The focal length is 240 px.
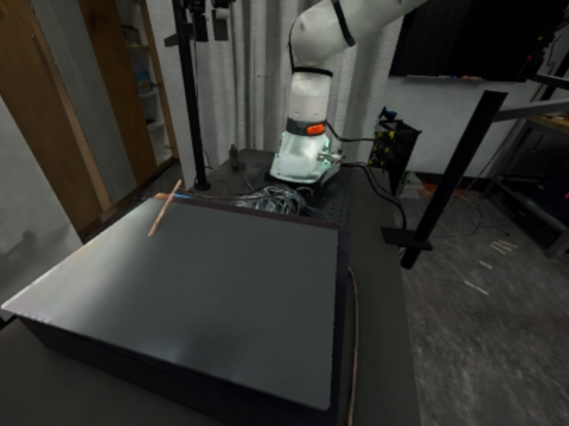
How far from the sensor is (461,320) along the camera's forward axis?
135.0cm

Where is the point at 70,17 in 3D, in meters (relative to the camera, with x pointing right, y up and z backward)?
(-1.214, 1.105, -1.300)

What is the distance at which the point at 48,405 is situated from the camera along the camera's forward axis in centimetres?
28.1

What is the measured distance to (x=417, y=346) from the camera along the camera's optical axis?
3.977 feet

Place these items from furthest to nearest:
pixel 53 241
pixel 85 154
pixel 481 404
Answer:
1. pixel 85 154
2. pixel 53 241
3. pixel 481 404

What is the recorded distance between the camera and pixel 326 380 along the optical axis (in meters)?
0.206

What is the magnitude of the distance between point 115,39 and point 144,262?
2087 mm

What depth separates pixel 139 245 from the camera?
32.5 cm

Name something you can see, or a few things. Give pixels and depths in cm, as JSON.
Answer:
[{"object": "light gray door panel", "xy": [77, 51], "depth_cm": 136.3}, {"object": "gray rectangular slab", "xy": [268, 265], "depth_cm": 31.2}]

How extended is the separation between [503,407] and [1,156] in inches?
91.33

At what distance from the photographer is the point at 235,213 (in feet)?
1.333

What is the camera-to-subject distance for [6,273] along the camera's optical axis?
101.7cm

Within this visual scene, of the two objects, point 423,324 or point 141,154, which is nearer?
point 423,324

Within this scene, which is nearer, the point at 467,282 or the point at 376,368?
the point at 376,368

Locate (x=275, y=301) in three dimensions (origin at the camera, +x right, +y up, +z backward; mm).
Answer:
(-12, -98, -268)

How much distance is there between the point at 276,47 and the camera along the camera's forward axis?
3.560 feet

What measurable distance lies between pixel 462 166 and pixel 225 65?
985 mm

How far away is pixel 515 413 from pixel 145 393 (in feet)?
4.705
